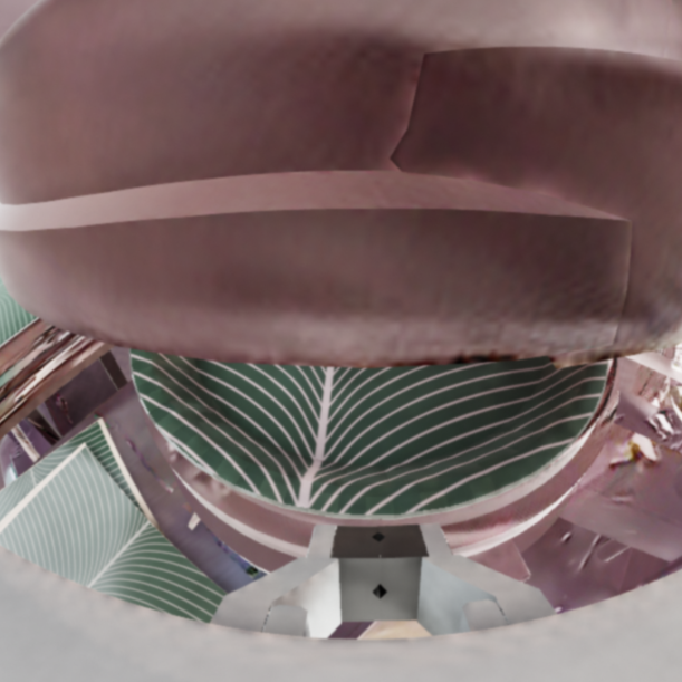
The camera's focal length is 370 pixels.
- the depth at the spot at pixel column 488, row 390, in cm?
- Approximately 18.0 cm.
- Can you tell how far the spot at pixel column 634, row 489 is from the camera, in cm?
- The spot at pixel column 634, row 489 sits about 18.1 cm away.
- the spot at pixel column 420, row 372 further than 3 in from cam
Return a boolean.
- True
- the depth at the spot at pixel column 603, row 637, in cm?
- About 2.3 cm.
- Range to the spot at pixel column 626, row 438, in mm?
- Close to 213 mm.
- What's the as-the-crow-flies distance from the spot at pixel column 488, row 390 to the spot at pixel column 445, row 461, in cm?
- 5.5 cm
